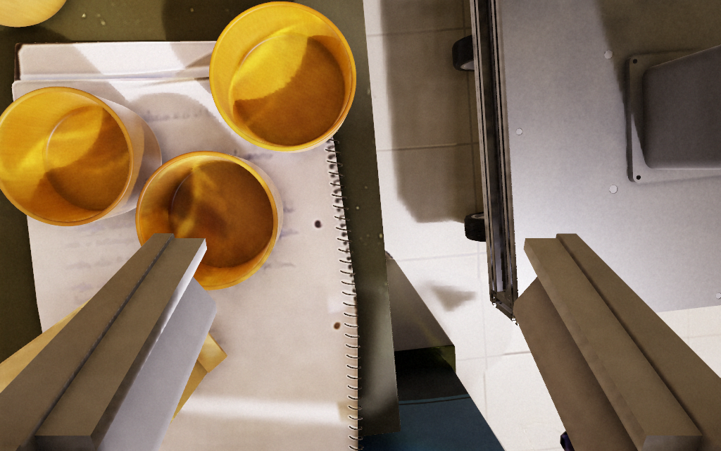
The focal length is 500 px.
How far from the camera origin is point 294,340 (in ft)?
1.241

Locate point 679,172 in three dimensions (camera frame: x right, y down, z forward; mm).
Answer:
(450, -75, 704)

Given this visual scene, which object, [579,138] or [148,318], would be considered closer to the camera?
[148,318]

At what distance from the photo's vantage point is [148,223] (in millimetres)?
313

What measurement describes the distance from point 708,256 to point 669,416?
81.3 centimetres

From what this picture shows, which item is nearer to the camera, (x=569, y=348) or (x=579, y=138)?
(x=569, y=348)

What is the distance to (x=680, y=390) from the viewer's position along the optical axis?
0.238 ft

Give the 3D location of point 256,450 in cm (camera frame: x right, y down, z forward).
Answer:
(-8.1, 17.4, 38.6)

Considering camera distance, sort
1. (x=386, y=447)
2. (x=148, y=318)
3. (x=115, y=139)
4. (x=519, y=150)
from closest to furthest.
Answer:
(x=148, y=318)
(x=115, y=139)
(x=386, y=447)
(x=519, y=150)

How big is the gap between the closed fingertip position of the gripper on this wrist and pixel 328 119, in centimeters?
23.3

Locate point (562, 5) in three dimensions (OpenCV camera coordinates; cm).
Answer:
(27.5, -30.0, 68.0)

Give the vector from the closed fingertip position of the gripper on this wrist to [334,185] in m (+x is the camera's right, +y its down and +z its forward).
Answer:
(-0.021, -0.036, 0.236)

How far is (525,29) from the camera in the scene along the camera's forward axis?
68.0 centimetres

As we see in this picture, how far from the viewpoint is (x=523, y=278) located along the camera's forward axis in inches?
28.33

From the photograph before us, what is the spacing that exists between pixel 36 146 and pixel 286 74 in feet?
0.562

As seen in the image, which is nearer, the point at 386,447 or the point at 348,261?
the point at 348,261

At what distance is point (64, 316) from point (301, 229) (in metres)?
0.184

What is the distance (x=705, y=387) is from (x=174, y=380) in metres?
0.091

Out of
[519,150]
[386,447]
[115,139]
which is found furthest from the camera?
[519,150]

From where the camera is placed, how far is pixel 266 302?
37.4 cm

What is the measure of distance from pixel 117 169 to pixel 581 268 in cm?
32.4

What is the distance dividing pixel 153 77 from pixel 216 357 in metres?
0.204

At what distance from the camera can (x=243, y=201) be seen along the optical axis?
0.351m

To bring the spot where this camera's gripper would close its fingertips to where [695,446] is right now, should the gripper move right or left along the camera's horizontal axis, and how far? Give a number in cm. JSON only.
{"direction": "right", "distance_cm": 4.4}

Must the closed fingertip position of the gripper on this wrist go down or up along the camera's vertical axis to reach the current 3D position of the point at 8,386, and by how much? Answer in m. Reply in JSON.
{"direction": "down", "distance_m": 0.017}

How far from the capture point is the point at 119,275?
10.0cm

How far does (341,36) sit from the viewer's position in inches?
11.67
